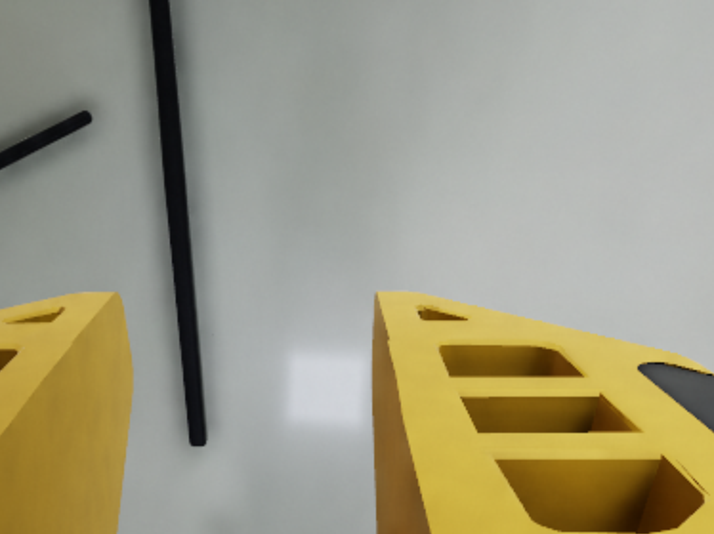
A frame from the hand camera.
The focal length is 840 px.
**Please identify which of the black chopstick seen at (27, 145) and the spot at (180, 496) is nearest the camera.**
The black chopstick seen at (27, 145) is in front.

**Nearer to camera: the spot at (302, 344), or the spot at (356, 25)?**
The spot at (356, 25), I think.

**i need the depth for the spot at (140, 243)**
Approximately 275 millimetres.

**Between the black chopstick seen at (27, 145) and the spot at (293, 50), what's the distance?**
Best guess: 86 millimetres.

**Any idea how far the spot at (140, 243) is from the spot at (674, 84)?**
Roughly 174 millimetres in a straight line.

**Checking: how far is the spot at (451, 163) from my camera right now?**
Roughly 265 millimetres from the viewpoint.

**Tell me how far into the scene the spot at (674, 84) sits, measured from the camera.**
255 millimetres, roughly.

